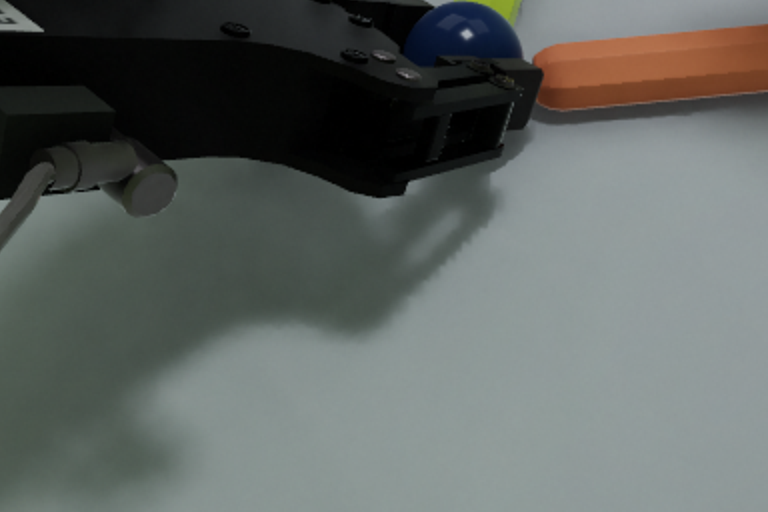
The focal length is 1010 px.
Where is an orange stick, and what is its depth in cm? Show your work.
Location: (745, 55)
Opposite edges: (681, 32), (687, 99)
Size in pixels = √((687 - 681)² + (99 - 32)²) = 67 px
Physical size ≈ 1.9 cm
Depth = focal length · physical size / size in pixels = 1010 · 1.9 / 67 = 28.6 cm
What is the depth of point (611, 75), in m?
0.280
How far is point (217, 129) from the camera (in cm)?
20.1
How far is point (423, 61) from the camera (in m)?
0.271
